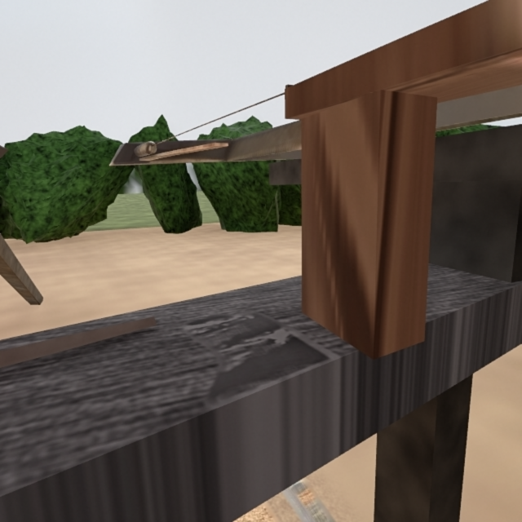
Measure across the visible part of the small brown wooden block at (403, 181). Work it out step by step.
Physical size ≈ 15.2 cm
Edge pixels: (403, 36), (403, 348)
Apparent size = 348 - 36 = 312 px
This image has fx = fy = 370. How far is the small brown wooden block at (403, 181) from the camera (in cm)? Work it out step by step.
Depth = focal length · physical size / apparent size = 370 · 15.2 / 312 = 18.0 cm
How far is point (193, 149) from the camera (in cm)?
44.9
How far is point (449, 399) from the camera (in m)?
0.387
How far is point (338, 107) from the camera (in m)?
0.203
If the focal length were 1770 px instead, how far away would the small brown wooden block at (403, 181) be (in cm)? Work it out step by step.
Depth = focal length · physical size / apparent size = 1770 · 15.2 / 312 = 86.2 cm
